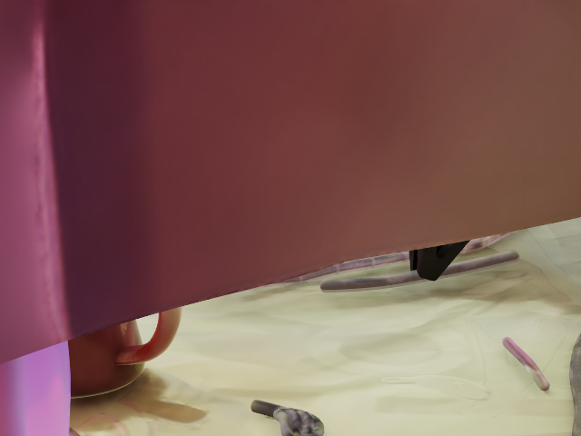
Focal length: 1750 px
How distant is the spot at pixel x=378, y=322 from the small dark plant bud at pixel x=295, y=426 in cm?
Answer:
The estimated distance from the spot at pixel x=378, y=322 to the small dark plant bud at pixel x=295, y=426 is 19.3 cm.
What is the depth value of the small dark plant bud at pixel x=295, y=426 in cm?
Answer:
From the viewpoint of this photo, the small dark plant bud at pixel x=295, y=426 is 83.6 cm away.
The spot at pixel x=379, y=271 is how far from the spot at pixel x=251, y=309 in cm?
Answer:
A string stretched from the spot at pixel x=251, y=309 to the spot at pixel x=379, y=271 would measure 11.7 cm.
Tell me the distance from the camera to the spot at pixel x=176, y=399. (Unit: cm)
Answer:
The depth of the spot at pixel x=176, y=399 is 89.2 cm.
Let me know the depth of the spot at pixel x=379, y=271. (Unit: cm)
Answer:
The distance between the camera and the spot at pixel x=379, y=271 comes out to 112.1 cm.
